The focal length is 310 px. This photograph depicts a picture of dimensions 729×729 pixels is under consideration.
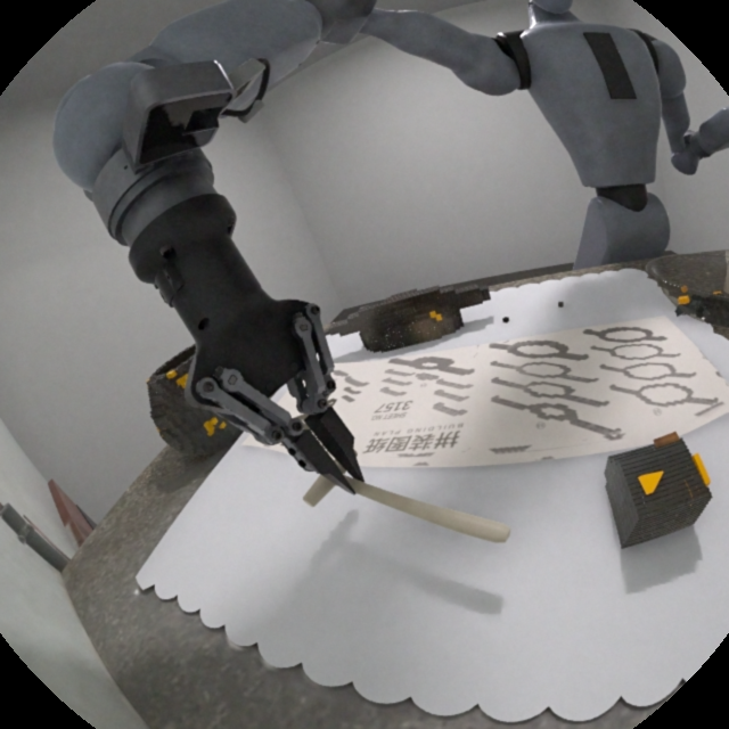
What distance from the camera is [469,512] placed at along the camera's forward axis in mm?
190

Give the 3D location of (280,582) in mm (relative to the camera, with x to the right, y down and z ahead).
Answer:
(-62, 161, 185)

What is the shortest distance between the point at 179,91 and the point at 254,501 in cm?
31.4

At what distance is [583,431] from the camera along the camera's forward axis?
19.8 centimetres

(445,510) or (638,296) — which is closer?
(445,510)

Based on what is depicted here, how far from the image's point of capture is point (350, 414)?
0.34 meters

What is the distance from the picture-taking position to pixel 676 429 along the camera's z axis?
0.15m

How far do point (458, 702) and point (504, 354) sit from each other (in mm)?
323

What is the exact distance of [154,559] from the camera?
0.727 ft

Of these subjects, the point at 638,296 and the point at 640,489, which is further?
the point at 638,296

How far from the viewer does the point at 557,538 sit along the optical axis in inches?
5.68

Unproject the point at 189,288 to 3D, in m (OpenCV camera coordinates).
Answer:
(-0.087, -0.038, 0.135)

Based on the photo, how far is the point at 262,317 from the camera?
0.540 ft

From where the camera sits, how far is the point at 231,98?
0.291 feet

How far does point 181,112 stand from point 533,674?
29.6 centimetres

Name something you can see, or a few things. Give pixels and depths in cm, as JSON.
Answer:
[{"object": "clear bowl", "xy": [697, 284], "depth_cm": 24.3}, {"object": "small black brick cube", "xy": [654, 472], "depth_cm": 11.2}, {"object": "instruction sheet", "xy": [679, 383], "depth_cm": 17.2}]

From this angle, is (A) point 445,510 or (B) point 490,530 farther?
(A) point 445,510

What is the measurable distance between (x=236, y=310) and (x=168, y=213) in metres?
0.06
